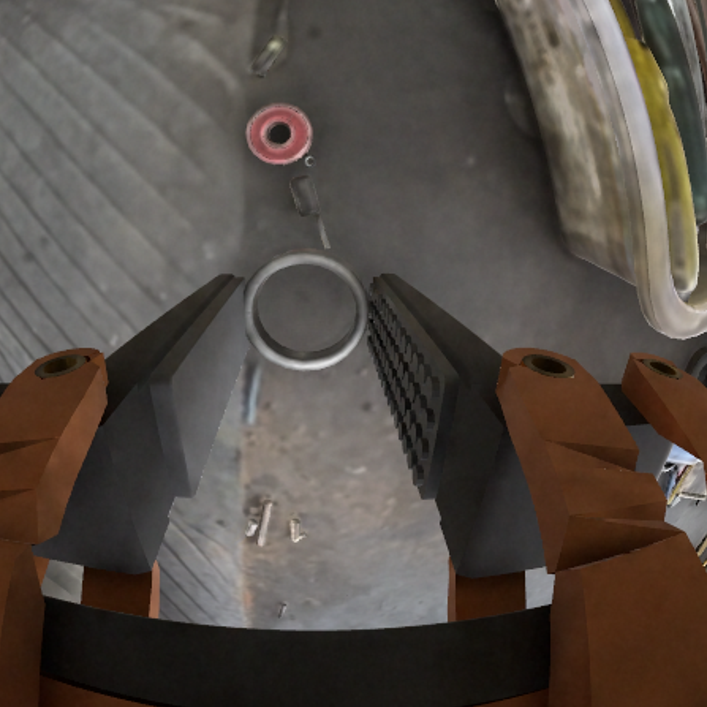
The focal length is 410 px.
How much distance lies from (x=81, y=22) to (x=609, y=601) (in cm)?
17.2

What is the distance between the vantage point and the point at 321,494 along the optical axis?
0.160 meters

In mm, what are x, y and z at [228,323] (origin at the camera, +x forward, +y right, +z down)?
(82, -26, -6)

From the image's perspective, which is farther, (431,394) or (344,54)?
(344,54)

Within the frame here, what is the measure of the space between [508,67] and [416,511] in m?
0.176

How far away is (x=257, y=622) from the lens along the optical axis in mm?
197

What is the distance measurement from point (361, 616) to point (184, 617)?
0.107 m

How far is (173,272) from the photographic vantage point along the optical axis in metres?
0.121

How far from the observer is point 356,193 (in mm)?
118

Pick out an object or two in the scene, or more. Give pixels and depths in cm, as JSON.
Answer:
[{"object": "silver bearing ring", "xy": [285, 359], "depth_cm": 10.8}]

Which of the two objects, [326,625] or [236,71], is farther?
[326,625]

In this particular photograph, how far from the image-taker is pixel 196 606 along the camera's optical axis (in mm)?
189

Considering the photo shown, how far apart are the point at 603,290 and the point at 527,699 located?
0.518ft

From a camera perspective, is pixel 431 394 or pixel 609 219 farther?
pixel 609 219

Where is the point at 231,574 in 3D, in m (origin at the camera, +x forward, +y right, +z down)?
(0.178, -0.059, 0.112)

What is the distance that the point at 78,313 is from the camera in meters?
0.121

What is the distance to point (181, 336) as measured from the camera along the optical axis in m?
0.059

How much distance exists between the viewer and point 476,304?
135 millimetres
